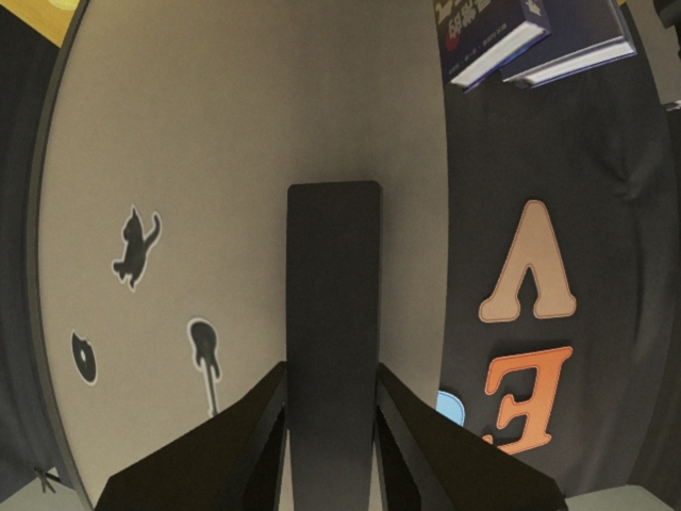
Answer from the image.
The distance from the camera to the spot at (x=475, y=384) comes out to 0.713 m.
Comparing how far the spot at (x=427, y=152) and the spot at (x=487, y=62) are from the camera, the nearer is the spot at (x=427, y=152).
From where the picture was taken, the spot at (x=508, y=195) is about 0.703 m away.
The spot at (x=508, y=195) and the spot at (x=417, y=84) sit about 0.693 m from each other.
